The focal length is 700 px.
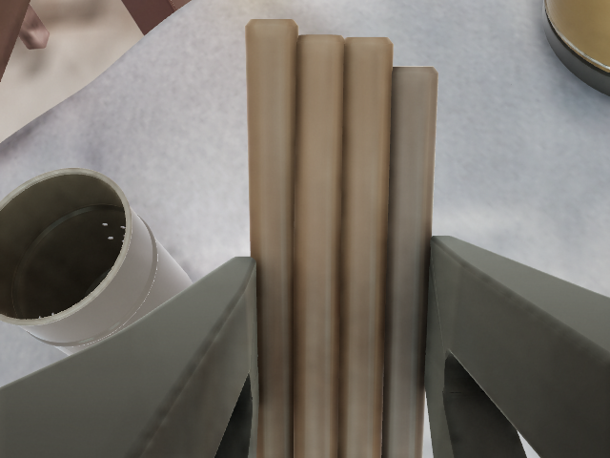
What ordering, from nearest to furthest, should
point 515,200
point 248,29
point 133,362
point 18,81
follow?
1. point 133,362
2. point 248,29
3. point 515,200
4. point 18,81

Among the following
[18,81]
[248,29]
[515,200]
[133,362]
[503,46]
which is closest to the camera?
[133,362]

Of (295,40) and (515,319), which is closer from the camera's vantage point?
(515,319)

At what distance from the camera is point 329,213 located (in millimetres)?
76

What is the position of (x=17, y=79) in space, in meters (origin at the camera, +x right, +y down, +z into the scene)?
(-0.584, -0.303, 1.426)

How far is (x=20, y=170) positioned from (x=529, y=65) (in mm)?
351

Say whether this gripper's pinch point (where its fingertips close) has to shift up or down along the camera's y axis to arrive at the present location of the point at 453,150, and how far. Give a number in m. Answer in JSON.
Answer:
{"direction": "up", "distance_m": 0.055}

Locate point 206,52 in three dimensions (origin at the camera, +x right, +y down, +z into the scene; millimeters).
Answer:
(-71, -127, 508)

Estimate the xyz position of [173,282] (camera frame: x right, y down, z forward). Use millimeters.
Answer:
(-70, 29, 377)

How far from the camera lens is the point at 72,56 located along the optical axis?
56.00 inches

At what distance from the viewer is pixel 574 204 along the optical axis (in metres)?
0.389

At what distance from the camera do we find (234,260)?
0.078m

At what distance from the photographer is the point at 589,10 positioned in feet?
1.239

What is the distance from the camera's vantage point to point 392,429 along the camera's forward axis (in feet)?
0.273

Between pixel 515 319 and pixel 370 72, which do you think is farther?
pixel 370 72

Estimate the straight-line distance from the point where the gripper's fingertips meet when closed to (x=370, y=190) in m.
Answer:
0.015

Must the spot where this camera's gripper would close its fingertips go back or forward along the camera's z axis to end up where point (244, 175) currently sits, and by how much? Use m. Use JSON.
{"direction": "forward", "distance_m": 0.364}

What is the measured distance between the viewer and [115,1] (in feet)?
4.838

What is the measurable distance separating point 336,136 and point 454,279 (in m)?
0.020

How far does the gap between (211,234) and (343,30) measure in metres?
0.175

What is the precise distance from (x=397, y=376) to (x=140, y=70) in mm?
472

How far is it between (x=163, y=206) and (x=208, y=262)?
0.055 meters

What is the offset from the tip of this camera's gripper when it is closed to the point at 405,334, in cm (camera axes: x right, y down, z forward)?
(0.7, 0.4, -0.4)

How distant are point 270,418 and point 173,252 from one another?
0.357 metres

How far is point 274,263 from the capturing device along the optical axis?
79mm

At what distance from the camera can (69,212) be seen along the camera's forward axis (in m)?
0.381

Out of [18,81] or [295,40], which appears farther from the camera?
[18,81]
